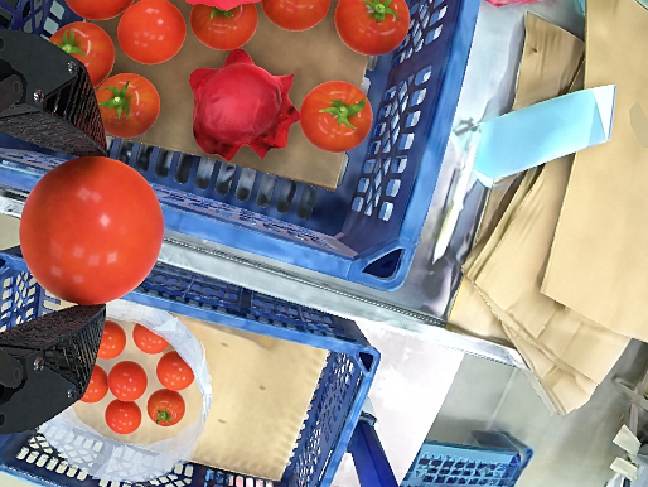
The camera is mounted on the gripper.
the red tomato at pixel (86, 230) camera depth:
5.7 in
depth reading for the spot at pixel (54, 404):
4.5 in
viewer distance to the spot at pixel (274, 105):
13.3 in
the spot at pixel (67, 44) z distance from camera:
11.2 in
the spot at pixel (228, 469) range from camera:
26.0 in
